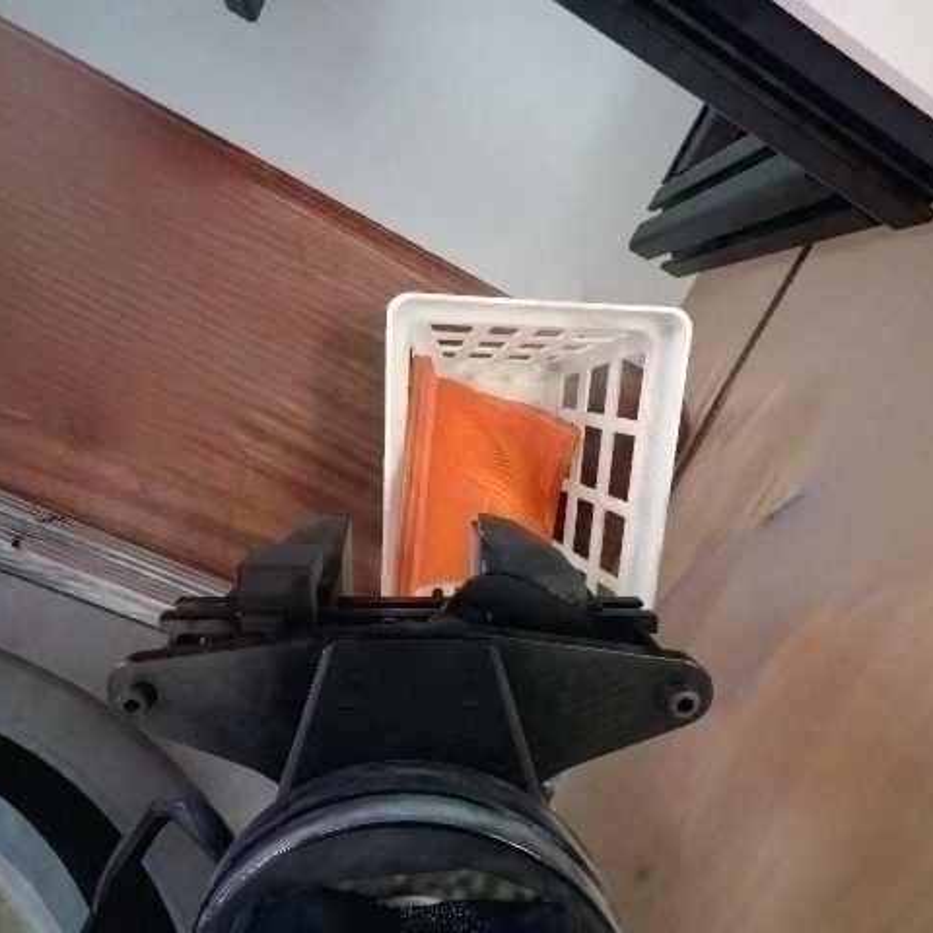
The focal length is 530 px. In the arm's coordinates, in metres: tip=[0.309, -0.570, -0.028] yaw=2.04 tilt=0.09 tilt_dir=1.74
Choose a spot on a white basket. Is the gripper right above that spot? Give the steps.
White basket: at (529, 378)
Where the gripper would land: (406, 530)
Gap right in the image ≈ 0.059 m
Gap up in the image ≈ 0.048 m
Image right, in the arm's axes = (cos(yaw), sin(yaw)) = (cos(2.04), sin(2.04)) = (-0.452, 0.892)
Image up, in the arm's axes = (-sin(yaw), cos(yaw)) = (-0.892, -0.452)
Move = gap right · image right + gap up · image up = 0.059 · (-0.452, 0.892) + 0.048 · (-0.892, -0.452) = (-0.069, 0.031) m
New position = tip + move = (0.309, -0.570) + (-0.069, 0.031) = (0.240, -0.539) m
Length of the move = √((-0.069)² + 0.031²) = 0.076 m
Lined up (within 0.02 m)? 0.076 ≥ 0.02, so no
